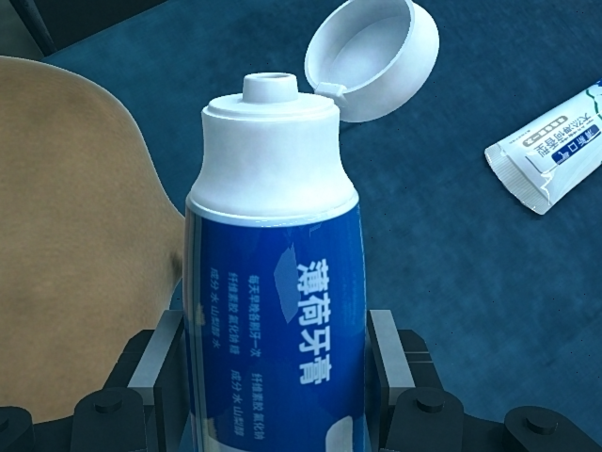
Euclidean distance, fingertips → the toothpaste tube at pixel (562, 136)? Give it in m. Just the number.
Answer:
0.310
